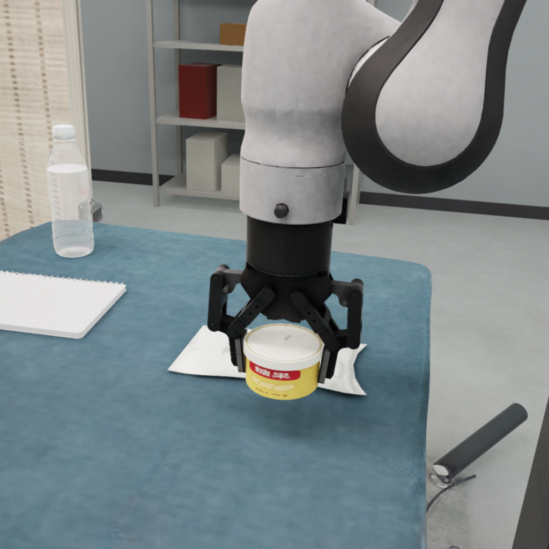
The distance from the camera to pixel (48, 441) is 0.579 metres.
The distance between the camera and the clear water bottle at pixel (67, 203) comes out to 0.966 metres.
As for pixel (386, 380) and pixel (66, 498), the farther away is pixel (386, 380).
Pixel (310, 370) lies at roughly 0.569 metres from the camera.
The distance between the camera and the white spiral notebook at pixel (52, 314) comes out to 0.799 metres.
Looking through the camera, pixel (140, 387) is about 0.668 metres away.
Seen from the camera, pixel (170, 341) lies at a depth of 0.763 metres.
